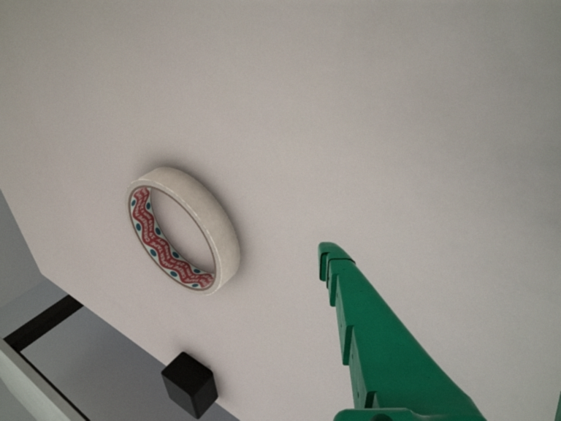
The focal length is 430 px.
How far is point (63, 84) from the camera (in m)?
0.305
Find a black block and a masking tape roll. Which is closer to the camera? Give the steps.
Black block: at (193, 382), depth ≈ 39.4 cm
Masking tape roll: at (195, 195), depth ≈ 25.8 cm
Depths: 25.8 < 39.4
Closer: masking tape roll
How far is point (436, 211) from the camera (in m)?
0.176
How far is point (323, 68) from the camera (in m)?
0.175
